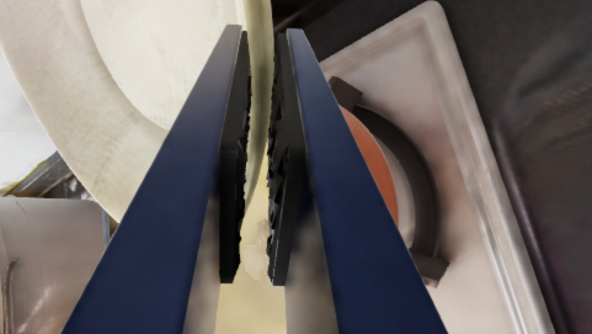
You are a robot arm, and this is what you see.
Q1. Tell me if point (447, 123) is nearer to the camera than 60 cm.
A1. yes

